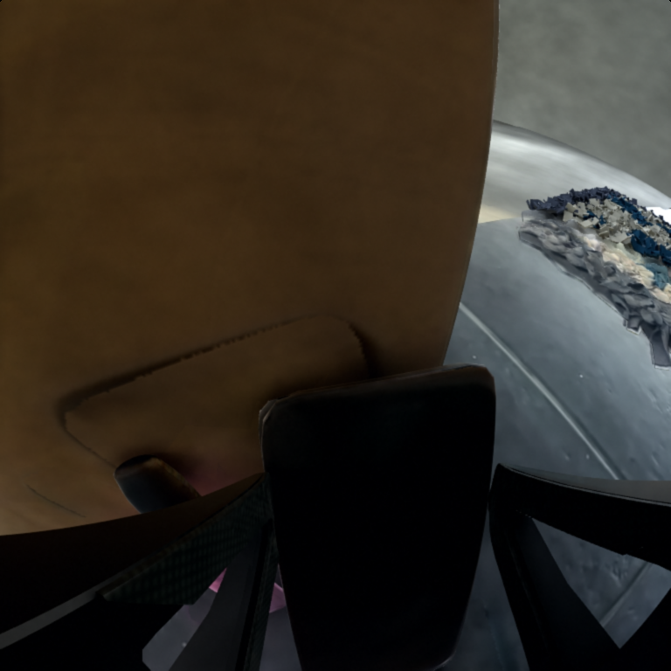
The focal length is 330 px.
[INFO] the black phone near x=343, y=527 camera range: 3.1 in
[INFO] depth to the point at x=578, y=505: 1.5 in
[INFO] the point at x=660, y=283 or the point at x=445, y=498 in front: the point at x=445, y=498
